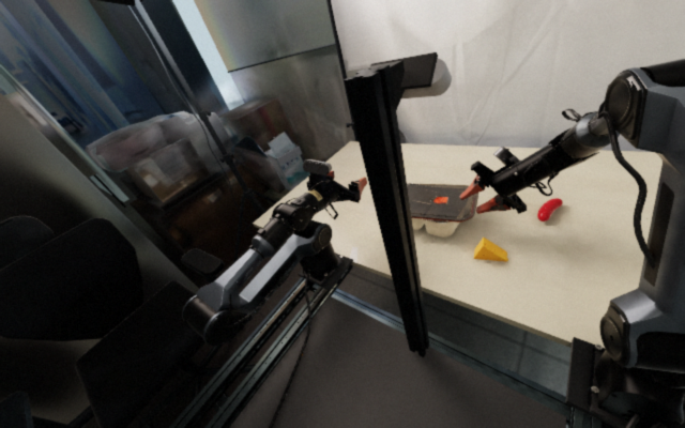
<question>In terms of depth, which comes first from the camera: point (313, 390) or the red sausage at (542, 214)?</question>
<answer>Point (313, 390)</answer>
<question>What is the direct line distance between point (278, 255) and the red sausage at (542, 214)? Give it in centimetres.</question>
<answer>66.5 cm</answer>
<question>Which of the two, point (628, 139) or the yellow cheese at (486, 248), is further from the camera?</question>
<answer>The yellow cheese at (486, 248)</answer>
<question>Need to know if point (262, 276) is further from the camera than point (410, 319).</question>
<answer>Yes</answer>
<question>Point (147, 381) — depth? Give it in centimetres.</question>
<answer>90.8 cm</answer>
